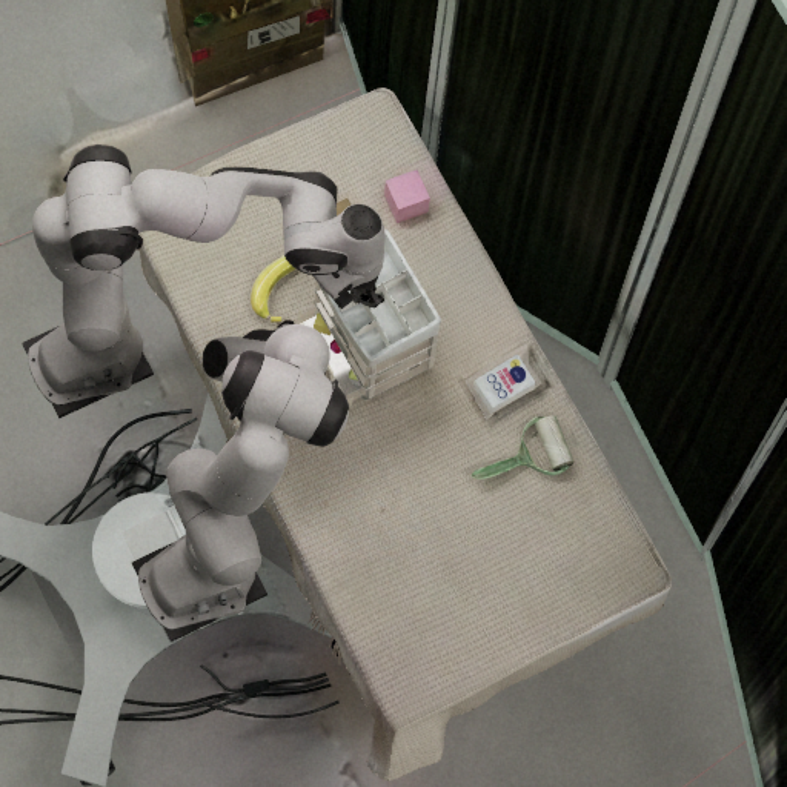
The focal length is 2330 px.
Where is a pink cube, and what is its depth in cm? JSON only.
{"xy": [400, 191], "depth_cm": 464.8}
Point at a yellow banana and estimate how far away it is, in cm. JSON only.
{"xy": [265, 285], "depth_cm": 460.3}
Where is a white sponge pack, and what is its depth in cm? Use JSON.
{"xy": [489, 389], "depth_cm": 454.7}
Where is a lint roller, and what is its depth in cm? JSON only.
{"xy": [523, 457], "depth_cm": 453.3}
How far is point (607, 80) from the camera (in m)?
4.273
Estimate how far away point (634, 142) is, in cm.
440.1
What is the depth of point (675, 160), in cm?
432.2
